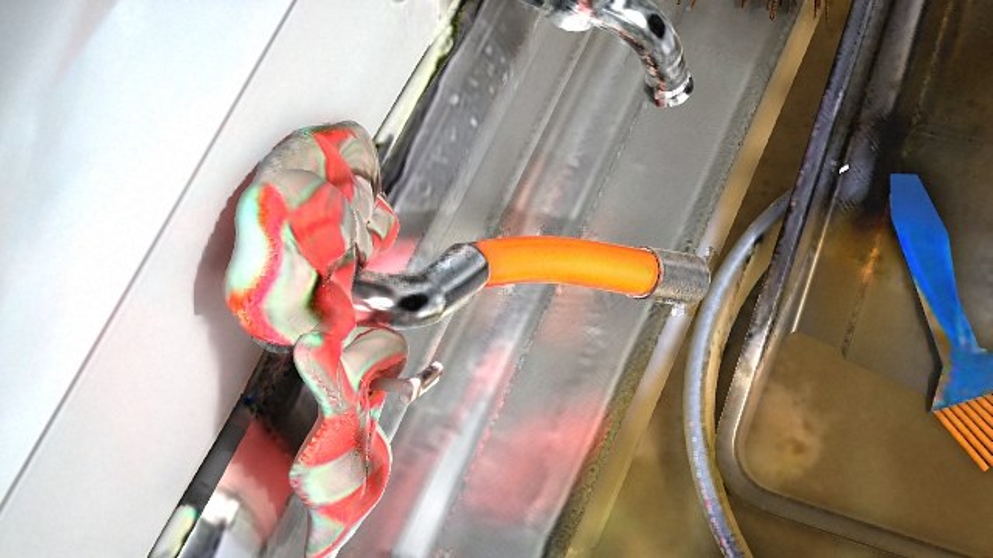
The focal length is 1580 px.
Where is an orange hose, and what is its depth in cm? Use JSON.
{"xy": [546, 267], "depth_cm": 65.1}
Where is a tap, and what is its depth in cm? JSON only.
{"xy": [419, 290], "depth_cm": 58.4}
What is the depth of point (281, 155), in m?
0.57
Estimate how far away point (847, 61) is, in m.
0.89
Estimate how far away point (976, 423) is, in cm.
87.2
